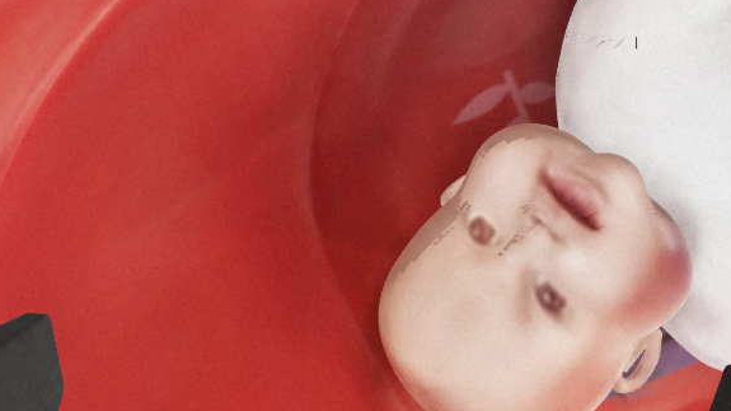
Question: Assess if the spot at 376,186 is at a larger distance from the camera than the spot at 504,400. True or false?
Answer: true

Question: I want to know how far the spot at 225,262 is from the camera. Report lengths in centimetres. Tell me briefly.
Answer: Depth: 32.9 cm.

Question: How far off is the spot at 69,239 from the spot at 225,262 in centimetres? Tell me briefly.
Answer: Just about 9.7 cm.

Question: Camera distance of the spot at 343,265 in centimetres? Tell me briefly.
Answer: Roughly 39.9 cm from the viewpoint.

